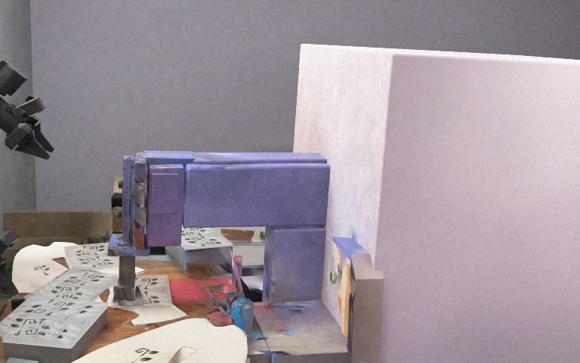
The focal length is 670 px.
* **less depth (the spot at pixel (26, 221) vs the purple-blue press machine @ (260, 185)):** purple-blue press machine @ (260, 185)
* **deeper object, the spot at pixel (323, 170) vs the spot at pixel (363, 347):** spot at pixel (323, 170)
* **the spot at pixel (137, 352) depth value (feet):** 4.3
